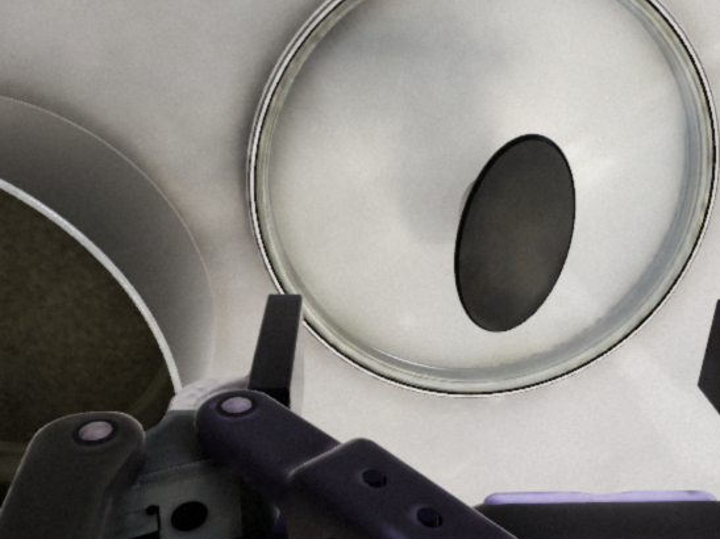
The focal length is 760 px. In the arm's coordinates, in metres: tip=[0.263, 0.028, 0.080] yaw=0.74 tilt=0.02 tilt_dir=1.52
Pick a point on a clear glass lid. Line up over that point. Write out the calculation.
Clear glass lid: pixel (448, 95)
Where the gripper would land: (461, 219)
Offset right in the image ≈ -0.002 m
Offset up in the image ≈ 0.030 m
Image right, in the arm's axes = (cos(yaw), sin(yaw)) = (cos(0.74), sin(0.74)) = (0.738, 0.674)
Image up, in the arm's axes = (-sin(yaw), cos(yaw)) = (-0.674, 0.738)
Move = offset right * image right + offset up * image up = -0.002 * (0.738, 0.674) + 0.030 * (-0.674, 0.738) = (-0.022, 0.021) m
New position = tip + move = (0.263, 0.028) + (-0.022, 0.021) = (0.241, 0.049) m
Distance to move = sqrt((-0.022)^2 + 0.021^2) = 0.030 m
Lined up to begin with (within 0.02 m)? 0.030 >= 0.02, so no
